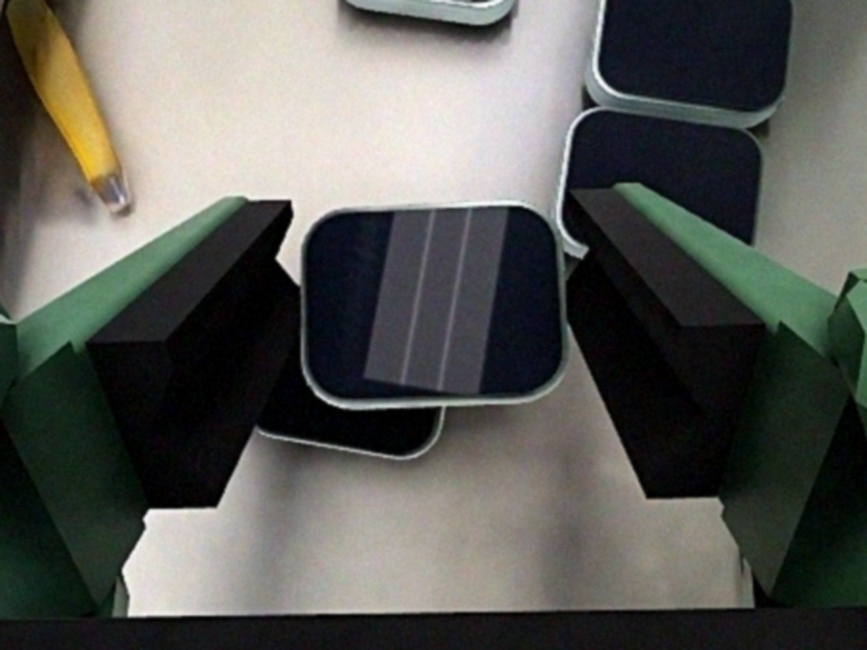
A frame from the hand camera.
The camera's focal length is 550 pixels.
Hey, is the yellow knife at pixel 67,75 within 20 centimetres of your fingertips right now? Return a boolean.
True

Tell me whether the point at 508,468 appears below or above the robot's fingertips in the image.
Below

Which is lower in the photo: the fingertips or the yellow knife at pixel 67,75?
The fingertips

